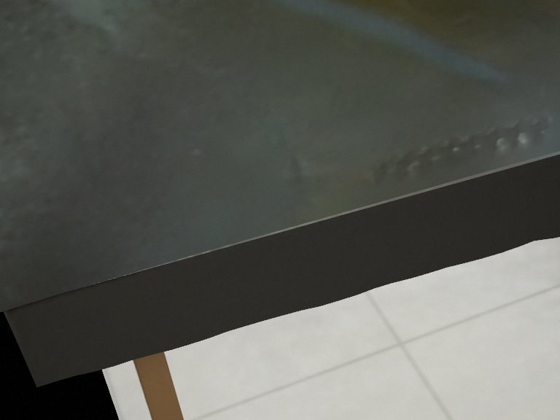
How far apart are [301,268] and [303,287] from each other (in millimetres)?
31

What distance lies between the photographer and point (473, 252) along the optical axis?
1387mm

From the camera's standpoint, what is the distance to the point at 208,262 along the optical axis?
1284 millimetres

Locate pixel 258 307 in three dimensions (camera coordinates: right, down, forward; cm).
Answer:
(-2.6, 11.8, 134.8)

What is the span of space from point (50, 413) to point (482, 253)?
570mm

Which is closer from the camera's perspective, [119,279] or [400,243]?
[119,279]

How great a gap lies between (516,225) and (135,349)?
0.491 meters

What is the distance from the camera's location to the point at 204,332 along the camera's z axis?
4.417ft

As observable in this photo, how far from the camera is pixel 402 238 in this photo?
134.3 cm

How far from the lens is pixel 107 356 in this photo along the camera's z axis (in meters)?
1.328

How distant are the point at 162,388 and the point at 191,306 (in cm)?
17.7

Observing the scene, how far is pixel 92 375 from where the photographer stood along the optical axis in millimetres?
1349

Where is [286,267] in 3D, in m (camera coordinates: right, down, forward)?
(0.007, 0.068, 1.320)

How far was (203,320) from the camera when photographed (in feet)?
4.378

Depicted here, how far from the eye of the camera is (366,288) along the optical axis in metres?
1.376

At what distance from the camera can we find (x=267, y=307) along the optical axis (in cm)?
135.2

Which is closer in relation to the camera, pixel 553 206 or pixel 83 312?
pixel 83 312

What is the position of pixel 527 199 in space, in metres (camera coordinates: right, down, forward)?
(0.302, -0.013, 1.359)

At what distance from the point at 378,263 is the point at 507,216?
170mm

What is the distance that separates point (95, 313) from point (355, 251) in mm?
315
